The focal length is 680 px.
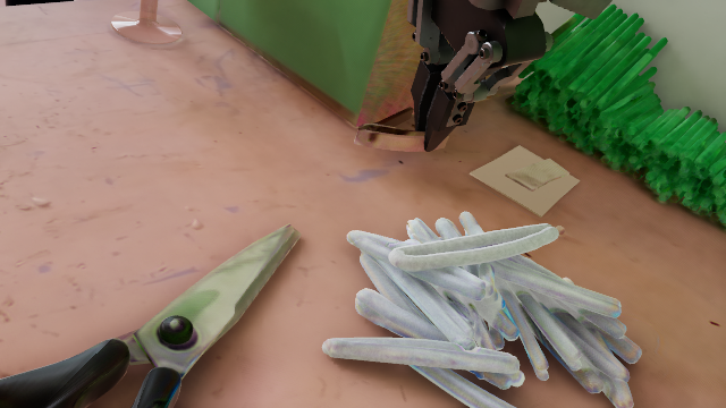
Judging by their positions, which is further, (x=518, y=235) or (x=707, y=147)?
(x=707, y=147)

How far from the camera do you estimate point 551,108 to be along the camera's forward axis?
536mm

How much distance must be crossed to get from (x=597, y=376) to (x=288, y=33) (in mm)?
309

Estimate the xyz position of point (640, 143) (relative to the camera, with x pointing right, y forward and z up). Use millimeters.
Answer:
(207, 505, 45)

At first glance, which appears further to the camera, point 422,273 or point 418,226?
point 418,226

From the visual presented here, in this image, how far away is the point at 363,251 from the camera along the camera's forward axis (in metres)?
0.34

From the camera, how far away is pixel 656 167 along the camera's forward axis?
1.645 feet

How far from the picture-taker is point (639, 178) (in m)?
0.51

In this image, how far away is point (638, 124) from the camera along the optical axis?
20.19 inches

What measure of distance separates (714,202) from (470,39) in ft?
0.88

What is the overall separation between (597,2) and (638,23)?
0.23 metres

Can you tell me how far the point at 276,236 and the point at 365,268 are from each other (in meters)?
0.05

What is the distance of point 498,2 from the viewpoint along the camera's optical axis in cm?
31.5

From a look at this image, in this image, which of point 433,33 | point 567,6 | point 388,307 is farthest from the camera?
point 433,33

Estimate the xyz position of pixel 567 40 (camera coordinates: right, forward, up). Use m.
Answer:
(0.170, 0.564, 0.136)

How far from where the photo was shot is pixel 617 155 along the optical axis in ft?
1.68

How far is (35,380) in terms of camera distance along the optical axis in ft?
0.76
